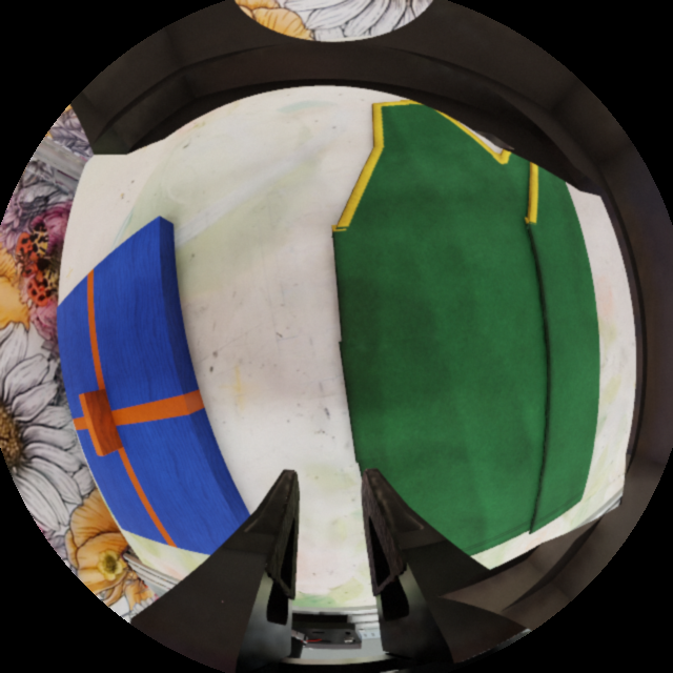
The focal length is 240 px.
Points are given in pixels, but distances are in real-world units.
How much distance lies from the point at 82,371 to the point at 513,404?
15.29 inches

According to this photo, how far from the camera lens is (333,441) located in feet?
0.497

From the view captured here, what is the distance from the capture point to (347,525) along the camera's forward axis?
0.495ft

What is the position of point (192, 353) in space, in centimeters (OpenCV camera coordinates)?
(-10.7, 1.3, 16.0)

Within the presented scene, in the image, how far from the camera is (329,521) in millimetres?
152

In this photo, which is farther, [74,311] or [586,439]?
[74,311]

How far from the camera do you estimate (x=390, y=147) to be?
5.63 inches

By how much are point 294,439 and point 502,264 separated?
7.36 inches

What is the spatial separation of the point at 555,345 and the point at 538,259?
6.5 cm

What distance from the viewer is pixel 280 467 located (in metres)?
0.155

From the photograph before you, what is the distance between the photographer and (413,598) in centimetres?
2.8

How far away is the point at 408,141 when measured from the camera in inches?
5.58

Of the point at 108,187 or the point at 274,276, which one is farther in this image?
the point at 108,187

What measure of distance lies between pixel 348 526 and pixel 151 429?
17.1cm

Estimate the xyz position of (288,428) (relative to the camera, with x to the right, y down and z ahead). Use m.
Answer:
(-0.032, 0.062, 0.154)

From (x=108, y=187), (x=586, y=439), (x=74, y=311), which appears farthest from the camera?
(x=108, y=187)

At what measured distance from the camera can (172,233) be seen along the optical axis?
0.524ft
